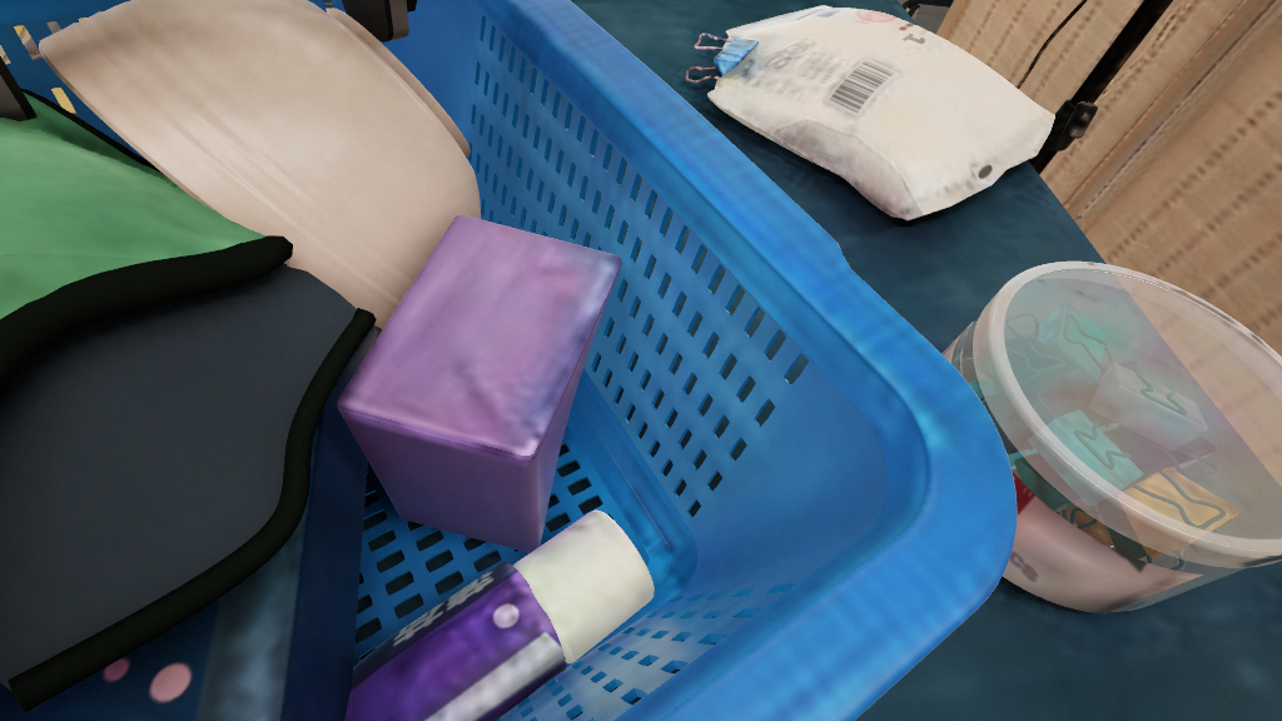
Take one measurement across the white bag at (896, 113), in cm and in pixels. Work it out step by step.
True size ≈ 17.8 cm
Endpoints: (751, 23), (998, 177)
Size in the image = √((998 − 751)² + (177 − 23)²) = 291 px
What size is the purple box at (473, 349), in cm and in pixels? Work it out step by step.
True size ≈ 8.9 cm
Endpoints: (423, 524), (510, 226)
Size in the image = √((510 − 423)² + (524 − 226)²) = 310 px
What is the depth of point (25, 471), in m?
0.08
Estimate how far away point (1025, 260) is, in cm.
29.4
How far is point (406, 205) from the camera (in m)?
0.15
